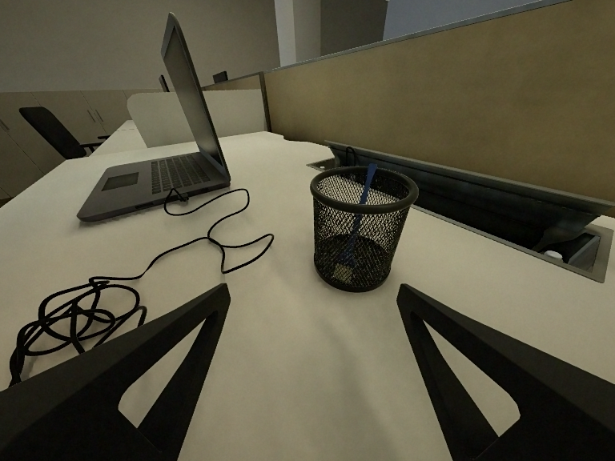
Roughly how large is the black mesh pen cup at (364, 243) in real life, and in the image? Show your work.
Physical span ≈ 12.5 cm
Edge pixels: (364, 166), (364, 292)
Apparent span = 292 - 166 = 126 px
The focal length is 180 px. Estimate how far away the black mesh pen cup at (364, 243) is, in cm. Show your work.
Distance from the camera = focal length · physical span / apparent span = 180 · 12.5 / 126 = 17.9 cm
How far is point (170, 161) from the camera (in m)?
0.541
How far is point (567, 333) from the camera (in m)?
0.145
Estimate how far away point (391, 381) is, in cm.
12.5
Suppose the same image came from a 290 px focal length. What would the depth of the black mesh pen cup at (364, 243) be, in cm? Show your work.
Distance from the camera = focal length · physical span / apparent span = 290 · 12.5 / 126 = 28.8 cm
